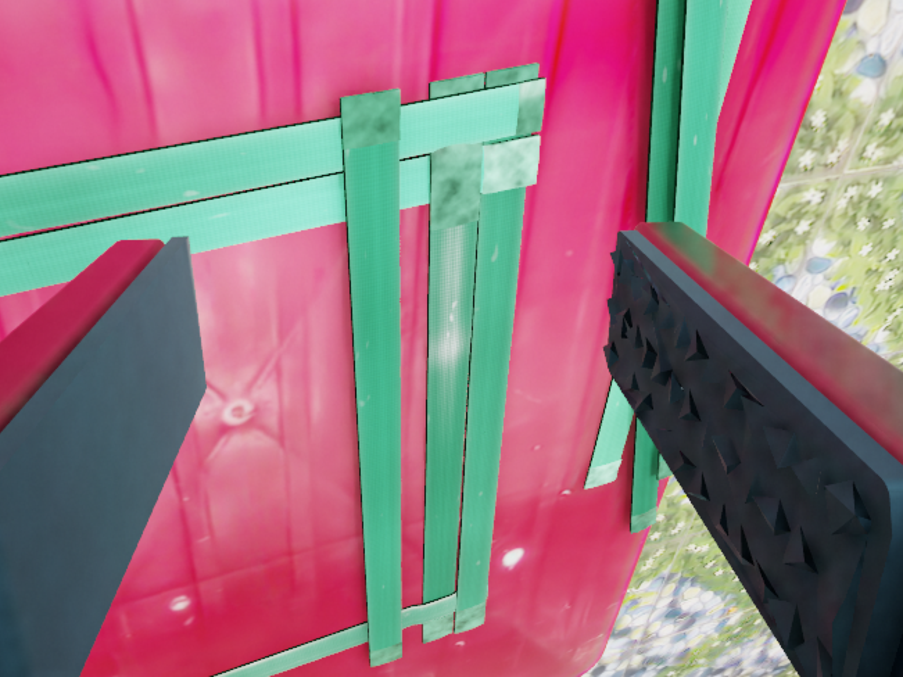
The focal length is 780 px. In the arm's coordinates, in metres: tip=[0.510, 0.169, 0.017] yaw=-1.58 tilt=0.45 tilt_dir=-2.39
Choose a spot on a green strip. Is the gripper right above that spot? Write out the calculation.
Green strip: pixel (380, 204)
Going straight down, the gripper lands at: (233, 22)
Error right in the picture ≈ 0.032 m
Error up in the picture ≈ -0.054 m
Picture right, in the arm's axes = (cos(yaw), sin(yaw)) = (cos(-1.58), sin(-1.58)) = (-0.009, -1.000)
Picture up, in the arm's axes = (-sin(yaw), cos(yaw)) = (1.000, -0.009)
Move = error right × picture right + error up × picture up = 0.032 × (-0.009, -1.000) + (-0.054) × (1.000, -0.009) = (-0.054, -0.032) m
Target = tip + move = (0.510, 0.169) + (-0.054, -0.032) = (0.456, 0.137) m
Distance to move = √((-0.054)² + (-0.032)²) = 0.063 m
Lined up (within 0.02 m)? 0.063 ≥ 0.02, so no
